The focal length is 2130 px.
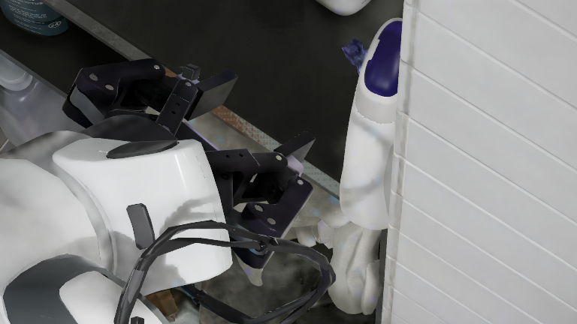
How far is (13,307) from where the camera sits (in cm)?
89.3

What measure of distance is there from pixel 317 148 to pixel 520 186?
0.37 metres

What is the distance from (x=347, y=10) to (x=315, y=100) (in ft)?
0.20

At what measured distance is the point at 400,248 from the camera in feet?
4.25

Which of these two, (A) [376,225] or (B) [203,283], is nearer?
(A) [376,225]

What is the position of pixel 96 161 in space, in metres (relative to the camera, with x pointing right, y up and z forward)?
(-0.088, 0.000, 0.970)

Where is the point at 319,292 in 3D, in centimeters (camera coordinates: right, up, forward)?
(1.5, -6.1, 100.1)

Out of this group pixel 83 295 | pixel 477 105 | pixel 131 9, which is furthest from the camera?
pixel 131 9

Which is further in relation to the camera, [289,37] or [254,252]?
[289,37]

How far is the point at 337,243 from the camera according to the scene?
1558 mm

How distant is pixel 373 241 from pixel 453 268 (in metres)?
0.27

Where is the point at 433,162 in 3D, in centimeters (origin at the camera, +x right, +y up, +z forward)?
(7.5, 0.0, 109.0)

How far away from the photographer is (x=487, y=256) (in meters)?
1.19

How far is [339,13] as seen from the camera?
4.621 ft

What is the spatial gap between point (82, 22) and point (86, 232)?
50.8cm

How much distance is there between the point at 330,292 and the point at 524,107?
2.289 ft

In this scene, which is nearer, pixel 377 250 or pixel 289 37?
pixel 289 37

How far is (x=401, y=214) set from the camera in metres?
1.22

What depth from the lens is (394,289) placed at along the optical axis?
4.619ft

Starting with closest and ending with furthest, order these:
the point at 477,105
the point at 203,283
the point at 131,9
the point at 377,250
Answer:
the point at 477,105, the point at 131,9, the point at 377,250, the point at 203,283

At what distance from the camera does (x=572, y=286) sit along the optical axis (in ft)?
3.72

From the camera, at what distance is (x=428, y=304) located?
1.38 m

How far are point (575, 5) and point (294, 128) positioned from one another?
0.61 m
